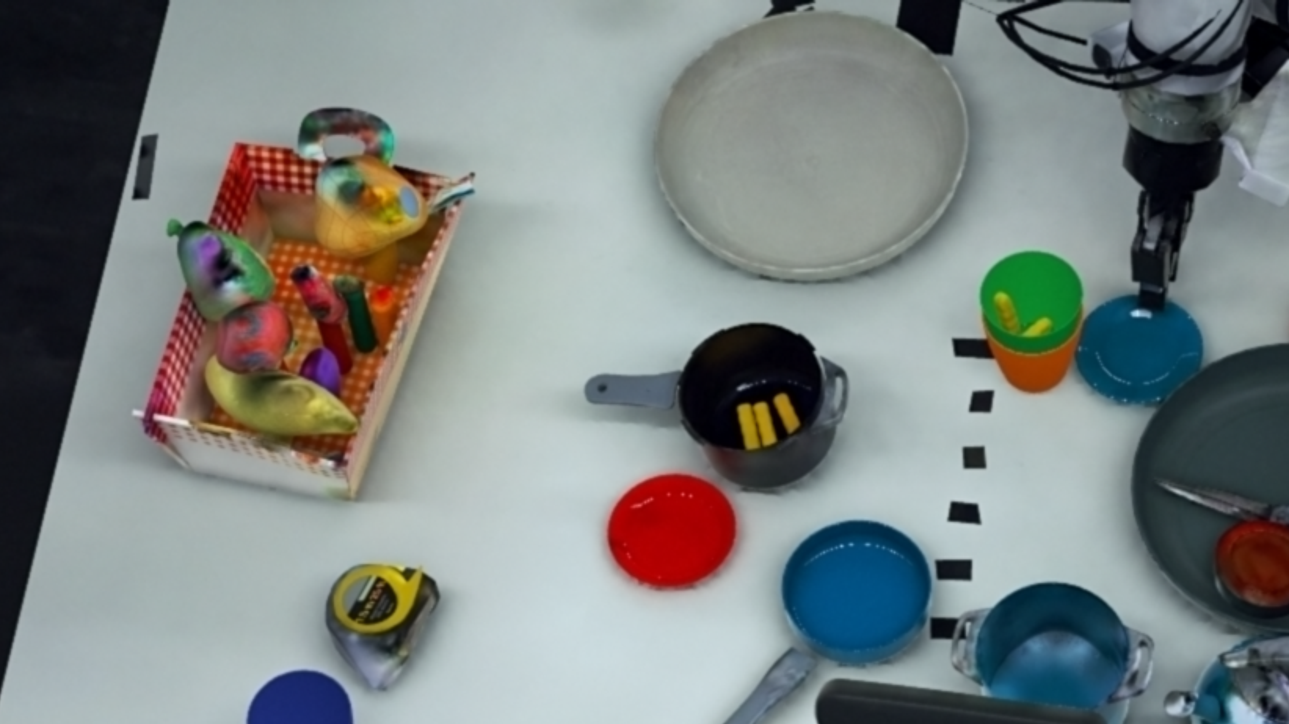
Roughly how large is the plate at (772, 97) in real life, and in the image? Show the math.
Physical size ≈ 25.0 cm
Opposite edges: (654, 144), (967, 144)
Apparent size = 967 − 654 = 313 px
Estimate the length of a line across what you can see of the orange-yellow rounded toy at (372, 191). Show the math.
Physical size ≈ 8.2 cm
Opposite edges: (337, 158), (415, 231)
Apparent size = √((415 − 337)² + (231 − 158)²) = 107 px
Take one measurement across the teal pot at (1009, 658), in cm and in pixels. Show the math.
Physical size ≈ 14.7 cm
Opposite edges: (961, 615), (1149, 683)
Apparent size = √((1149 − 961)² + (683 − 615)²) = 200 px
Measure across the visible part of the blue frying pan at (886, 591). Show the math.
Physical size ≈ 11.2 cm
Opposite edges: (782, 592), (931, 592)
Apparent size = 931 − 782 = 149 px
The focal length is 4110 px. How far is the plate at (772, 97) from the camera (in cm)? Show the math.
Depth = focal length × physical size / apparent size = 4110 × 25.0 / 313 = 328.3 cm
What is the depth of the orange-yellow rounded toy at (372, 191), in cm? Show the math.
Depth = focal length × physical size / apparent size = 4110 × 8.2 / 107 = 315.0 cm
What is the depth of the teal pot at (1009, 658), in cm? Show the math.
Depth = focal length × physical size / apparent size = 4110 × 14.7 / 200 = 302.1 cm
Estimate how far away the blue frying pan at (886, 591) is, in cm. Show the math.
Depth = focal length × physical size / apparent size = 4110 × 11.2 / 149 = 308.9 cm
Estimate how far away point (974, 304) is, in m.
3.220
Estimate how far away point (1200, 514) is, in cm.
311.1
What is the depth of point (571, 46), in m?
3.369
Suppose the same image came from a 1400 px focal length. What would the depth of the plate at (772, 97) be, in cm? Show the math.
Depth = focal length × physical size / apparent size = 1400 × 25.0 / 313 = 111.8 cm
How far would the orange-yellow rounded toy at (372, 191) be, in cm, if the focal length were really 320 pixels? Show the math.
Depth = focal length × physical size / apparent size = 320 × 8.2 / 107 = 24.5 cm
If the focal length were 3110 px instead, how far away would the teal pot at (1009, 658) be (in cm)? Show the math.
Depth = focal length × physical size / apparent size = 3110 × 14.7 / 200 = 228.6 cm
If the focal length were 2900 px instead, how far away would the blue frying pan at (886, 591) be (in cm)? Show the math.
Depth = focal length × physical size / apparent size = 2900 × 11.2 / 149 = 218.0 cm
